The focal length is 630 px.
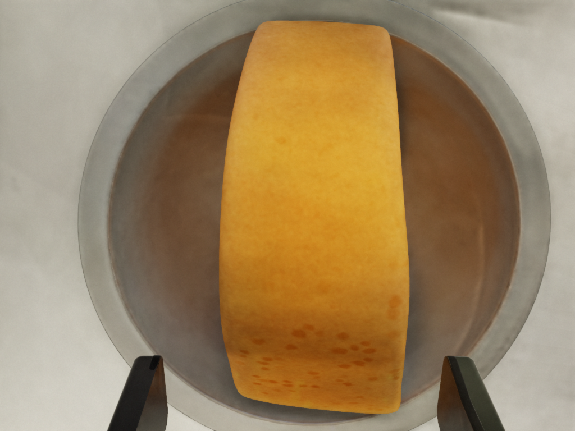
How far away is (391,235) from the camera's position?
0.504ft

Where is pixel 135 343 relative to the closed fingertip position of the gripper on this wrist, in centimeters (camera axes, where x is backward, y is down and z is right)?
(-5.7, 0.6, -5.9)

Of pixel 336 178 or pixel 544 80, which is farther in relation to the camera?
pixel 544 80

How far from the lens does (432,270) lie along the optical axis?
26.1cm

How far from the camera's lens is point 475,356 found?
0.741 ft

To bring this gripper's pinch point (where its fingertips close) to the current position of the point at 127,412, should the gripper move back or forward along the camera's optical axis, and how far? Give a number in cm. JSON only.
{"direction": "back", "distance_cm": 3.2}

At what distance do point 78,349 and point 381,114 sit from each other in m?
0.140

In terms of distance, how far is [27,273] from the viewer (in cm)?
22.4

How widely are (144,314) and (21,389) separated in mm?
51

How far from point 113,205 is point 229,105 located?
6.3cm

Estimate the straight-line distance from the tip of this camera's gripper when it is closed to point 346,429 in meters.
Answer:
0.073

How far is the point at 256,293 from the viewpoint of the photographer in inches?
6.34

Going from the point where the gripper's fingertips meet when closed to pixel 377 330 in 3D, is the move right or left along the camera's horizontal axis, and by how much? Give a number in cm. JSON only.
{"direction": "right", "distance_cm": 1.9}

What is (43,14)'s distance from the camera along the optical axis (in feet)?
0.700

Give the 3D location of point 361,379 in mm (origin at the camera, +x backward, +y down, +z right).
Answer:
(-189, 49, 22)

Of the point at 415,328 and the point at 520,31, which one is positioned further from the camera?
the point at 415,328

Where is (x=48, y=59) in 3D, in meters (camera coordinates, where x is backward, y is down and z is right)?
(-0.215, -0.053, -0.082)

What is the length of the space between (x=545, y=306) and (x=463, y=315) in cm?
3.0

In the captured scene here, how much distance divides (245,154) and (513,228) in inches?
4.50

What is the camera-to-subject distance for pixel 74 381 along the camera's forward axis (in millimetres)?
229

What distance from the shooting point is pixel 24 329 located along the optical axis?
0.743ft

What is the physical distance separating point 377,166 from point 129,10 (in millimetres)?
111

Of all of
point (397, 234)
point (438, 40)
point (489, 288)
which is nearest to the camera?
point (397, 234)

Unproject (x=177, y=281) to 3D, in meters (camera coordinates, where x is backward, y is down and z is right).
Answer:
(-0.257, 0.027, -0.045)

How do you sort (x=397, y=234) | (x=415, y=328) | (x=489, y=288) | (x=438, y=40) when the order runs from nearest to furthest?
(x=397, y=234), (x=438, y=40), (x=489, y=288), (x=415, y=328)

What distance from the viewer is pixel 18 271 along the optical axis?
224 mm

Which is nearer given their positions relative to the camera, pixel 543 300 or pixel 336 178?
pixel 336 178
